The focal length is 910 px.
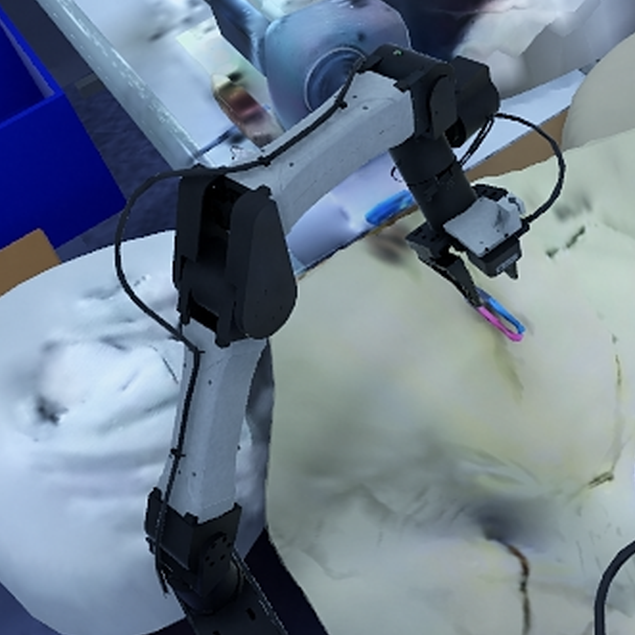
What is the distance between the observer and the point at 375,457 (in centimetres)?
100.3

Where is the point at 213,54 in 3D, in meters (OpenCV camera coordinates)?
(-0.177, -0.451, 1.599)

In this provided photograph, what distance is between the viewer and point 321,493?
3.446 feet

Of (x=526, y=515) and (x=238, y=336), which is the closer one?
(x=238, y=336)

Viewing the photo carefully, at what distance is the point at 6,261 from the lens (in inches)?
72.56

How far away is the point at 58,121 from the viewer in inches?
92.17

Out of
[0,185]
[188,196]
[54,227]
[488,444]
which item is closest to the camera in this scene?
[188,196]

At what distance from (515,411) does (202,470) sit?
12.69 inches

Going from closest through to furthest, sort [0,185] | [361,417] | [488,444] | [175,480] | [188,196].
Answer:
[188,196], [175,480], [488,444], [361,417], [0,185]

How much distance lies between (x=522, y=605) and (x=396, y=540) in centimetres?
16.2

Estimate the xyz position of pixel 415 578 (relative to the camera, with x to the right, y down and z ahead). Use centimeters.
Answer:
(10.3, 27.4, 93.5)

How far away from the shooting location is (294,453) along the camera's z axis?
3.599 feet

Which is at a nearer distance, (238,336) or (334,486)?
(238,336)

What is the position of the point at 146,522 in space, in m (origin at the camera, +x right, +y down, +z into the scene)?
(-0.166, 0.200, 0.883)

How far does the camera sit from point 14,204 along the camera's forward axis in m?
2.417

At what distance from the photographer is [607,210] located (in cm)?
101.0

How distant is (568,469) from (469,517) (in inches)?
4.54

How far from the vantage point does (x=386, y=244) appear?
1.152 metres

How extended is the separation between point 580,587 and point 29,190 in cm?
196.2

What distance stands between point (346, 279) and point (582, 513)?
17.32 inches

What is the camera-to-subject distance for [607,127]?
118.1 cm

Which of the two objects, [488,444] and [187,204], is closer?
[187,204]

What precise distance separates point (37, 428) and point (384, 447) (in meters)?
0.459
